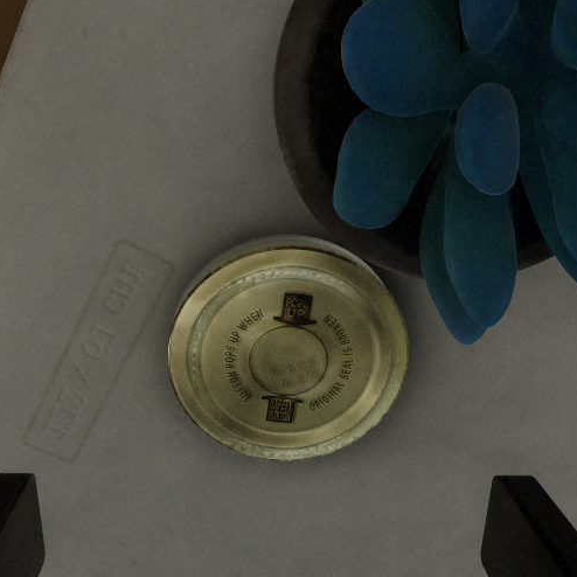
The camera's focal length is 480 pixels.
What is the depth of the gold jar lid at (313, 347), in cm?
12.9
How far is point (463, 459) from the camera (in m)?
0.152
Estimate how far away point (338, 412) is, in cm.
13.6
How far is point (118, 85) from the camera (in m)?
0.121
